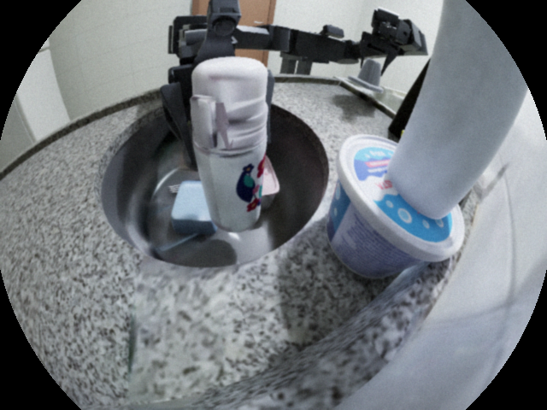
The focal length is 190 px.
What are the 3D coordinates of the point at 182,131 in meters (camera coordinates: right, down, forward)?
(-0.080, -0.065, 0.149)

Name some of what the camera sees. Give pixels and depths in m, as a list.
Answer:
- grey tapered container (365, 75): 0.381 m

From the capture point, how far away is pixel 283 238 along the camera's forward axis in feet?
1.07

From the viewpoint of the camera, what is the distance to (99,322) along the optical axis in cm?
8.6

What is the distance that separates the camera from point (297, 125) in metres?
0.32

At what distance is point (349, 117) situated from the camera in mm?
347

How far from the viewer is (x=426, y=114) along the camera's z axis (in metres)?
0.07

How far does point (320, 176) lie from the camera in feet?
0.90

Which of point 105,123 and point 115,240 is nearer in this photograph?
point 115,240

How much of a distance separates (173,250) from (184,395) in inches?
9.59

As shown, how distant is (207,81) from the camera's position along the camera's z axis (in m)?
0.10

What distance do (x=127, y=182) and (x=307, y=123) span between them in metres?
0.33

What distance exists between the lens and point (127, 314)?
99mm

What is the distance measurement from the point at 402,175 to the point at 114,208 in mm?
331

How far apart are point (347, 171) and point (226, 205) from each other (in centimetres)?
12.8

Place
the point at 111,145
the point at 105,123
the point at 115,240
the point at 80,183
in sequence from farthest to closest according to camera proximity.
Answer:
the point at 105,123
the point at 111,145
the point at 80,183
the point at 115,240

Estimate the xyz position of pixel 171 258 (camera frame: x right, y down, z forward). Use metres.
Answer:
(-0.166, 0.087, 0.276)

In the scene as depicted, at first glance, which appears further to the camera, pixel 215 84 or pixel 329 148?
pixel 329 148
